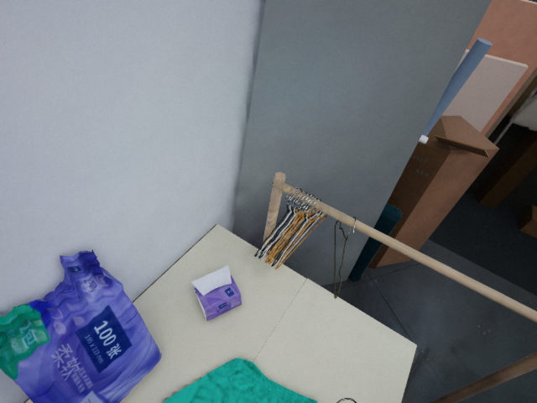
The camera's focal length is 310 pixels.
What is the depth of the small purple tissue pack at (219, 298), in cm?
95.2
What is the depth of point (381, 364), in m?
0.92
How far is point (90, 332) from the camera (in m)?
0.66
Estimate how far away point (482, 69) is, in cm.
170.0
